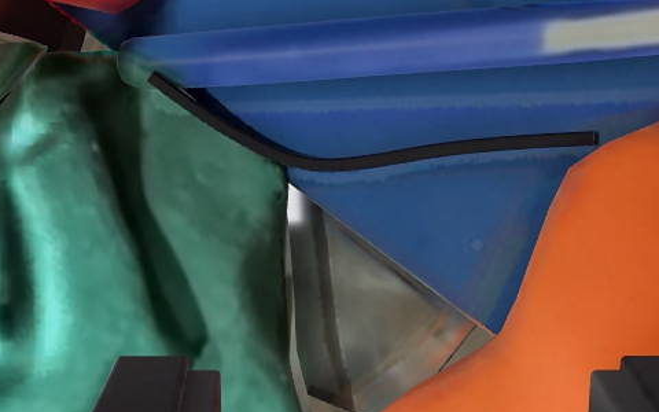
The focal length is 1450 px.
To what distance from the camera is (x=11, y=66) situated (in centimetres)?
34.1

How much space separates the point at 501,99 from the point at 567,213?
0.04m

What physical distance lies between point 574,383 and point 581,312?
15mm

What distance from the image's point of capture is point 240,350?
32.3cm

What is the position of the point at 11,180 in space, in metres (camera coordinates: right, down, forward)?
(-0.071, -0.006, 0.321)

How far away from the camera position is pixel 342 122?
332 mm

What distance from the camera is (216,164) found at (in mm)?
333

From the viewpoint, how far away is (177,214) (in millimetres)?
331

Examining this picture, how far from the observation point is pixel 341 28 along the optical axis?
32.1cm

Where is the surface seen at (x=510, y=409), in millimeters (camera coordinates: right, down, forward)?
(37, 42, 299)

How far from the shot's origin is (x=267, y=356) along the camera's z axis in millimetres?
327

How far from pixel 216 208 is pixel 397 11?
0.198 ft

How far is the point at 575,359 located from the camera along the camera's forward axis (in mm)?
292

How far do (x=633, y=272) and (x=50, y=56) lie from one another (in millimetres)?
140
